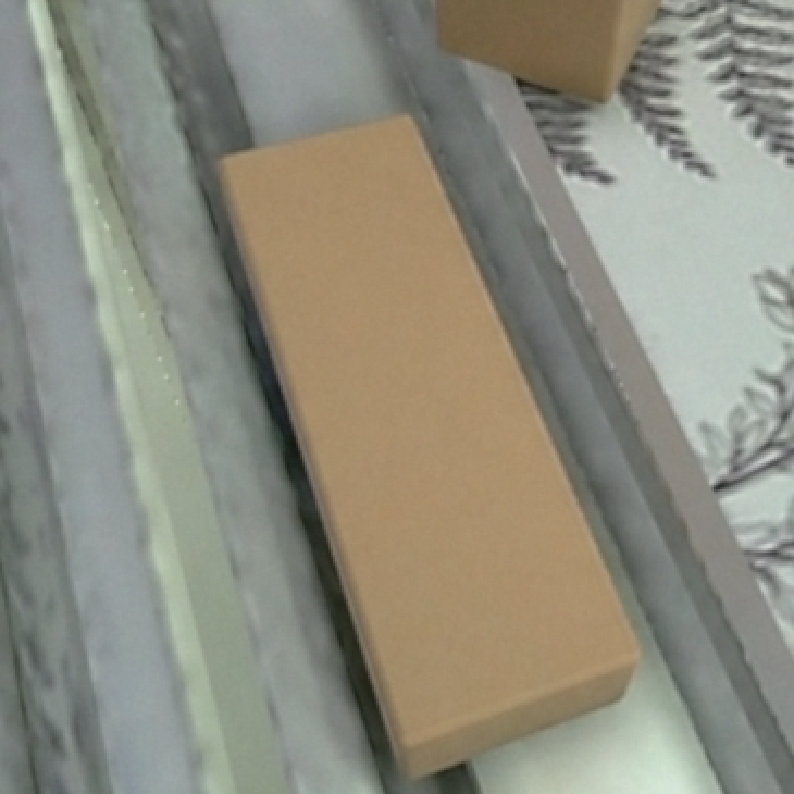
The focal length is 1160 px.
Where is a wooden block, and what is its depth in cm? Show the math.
Pixel: (462, 629)
Opposite edges: (309, 471), (534, 401)
Apparent span = √((534 - 309)² + (471 - 401)²) = 236 px
Physical span ≈ 2.4 cm
Distance = focal length × physical span / apparent span = 1160 × 2.4 / 236 = 11.8 cm
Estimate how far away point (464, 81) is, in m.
0.178
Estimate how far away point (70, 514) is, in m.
0.166
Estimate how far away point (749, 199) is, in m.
0.143
